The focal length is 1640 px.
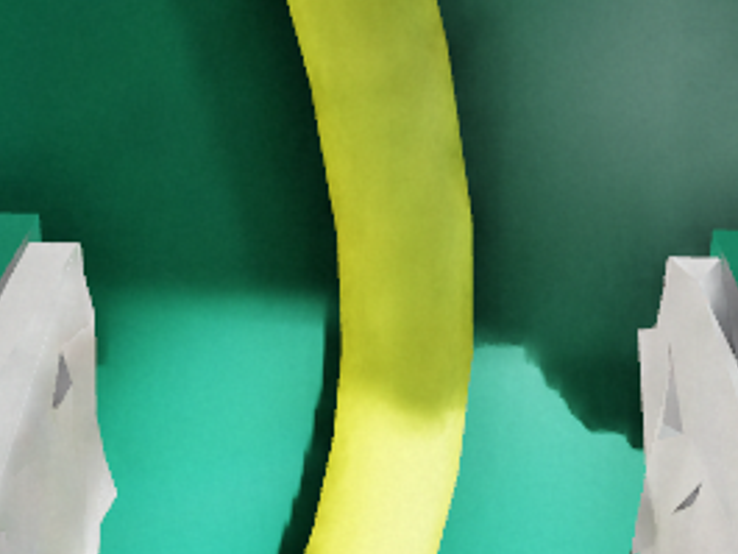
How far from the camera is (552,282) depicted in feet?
0.251

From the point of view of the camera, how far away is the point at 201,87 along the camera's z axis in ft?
0.240

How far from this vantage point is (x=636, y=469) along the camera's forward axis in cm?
8.0

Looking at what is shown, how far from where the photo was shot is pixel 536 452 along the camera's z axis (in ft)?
0.262

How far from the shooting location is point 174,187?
75 mm

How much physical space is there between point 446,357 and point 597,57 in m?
0.015

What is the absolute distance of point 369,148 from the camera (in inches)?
2.65

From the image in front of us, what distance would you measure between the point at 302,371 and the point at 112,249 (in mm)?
11

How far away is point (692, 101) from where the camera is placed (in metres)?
0.073

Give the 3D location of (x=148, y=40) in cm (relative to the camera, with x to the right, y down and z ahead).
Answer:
(-1.0, -1.0, 7.2)

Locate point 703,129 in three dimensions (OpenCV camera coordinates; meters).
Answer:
(0.015, -0.007, 0.073)

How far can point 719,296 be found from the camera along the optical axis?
0.211 feet

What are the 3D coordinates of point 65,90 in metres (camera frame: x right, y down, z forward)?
(-0.014, -0.008, 0.073)

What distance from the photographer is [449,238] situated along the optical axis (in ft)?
0.227
